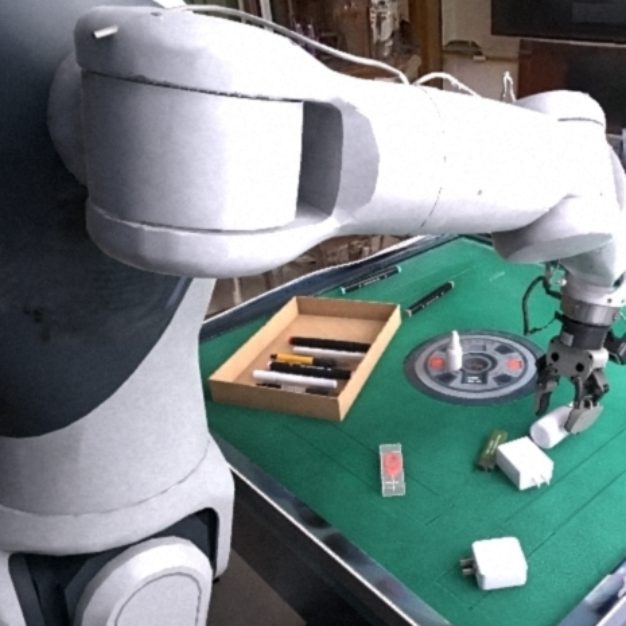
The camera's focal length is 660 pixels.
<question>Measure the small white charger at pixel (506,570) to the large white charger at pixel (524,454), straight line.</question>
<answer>Around 19.0cm, point to point.</answer>
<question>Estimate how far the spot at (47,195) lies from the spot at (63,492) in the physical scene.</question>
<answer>About 26.5cm, straight-line.</answer>
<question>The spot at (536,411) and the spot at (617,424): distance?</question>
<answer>approx 12.0cm</answer>
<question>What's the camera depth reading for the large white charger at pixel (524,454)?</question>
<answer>I'd estimate 79.8cm.</answer>
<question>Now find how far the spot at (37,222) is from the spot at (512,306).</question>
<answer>Just about 95.2cm.</answer>
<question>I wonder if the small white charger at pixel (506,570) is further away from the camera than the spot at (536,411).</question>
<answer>Nope.</answer>
